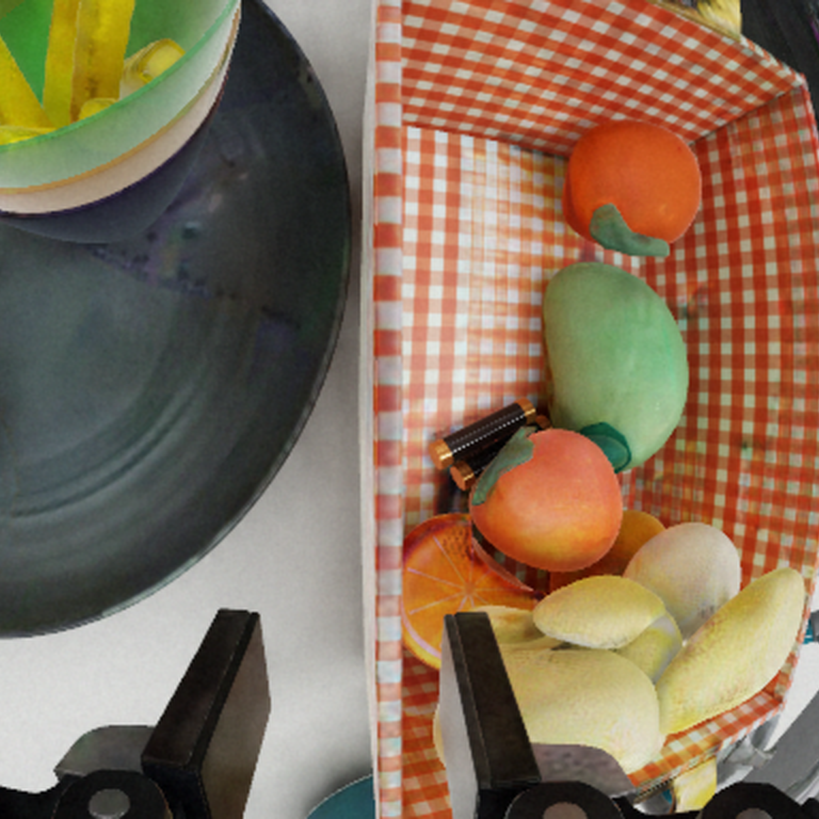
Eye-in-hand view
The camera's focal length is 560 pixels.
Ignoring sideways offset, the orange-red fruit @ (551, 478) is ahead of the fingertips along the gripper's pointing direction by 0.087 m.
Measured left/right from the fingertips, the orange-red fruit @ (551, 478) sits 0.058 m to the right.
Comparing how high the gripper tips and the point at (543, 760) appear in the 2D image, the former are higher.
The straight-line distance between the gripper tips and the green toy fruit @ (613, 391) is 0.139 m.
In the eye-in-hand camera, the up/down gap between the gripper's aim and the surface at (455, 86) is 0.136 m up.
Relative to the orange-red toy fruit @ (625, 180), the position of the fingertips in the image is lower.
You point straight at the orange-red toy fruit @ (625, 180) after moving 0.087 m to the right and 0.101 m up.
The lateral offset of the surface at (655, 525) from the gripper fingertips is 0.114 m to the right.
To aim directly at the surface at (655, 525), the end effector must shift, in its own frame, down.
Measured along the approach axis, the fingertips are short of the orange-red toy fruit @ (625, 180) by 0.103 m.
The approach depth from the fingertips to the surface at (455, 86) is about 0.121 m.
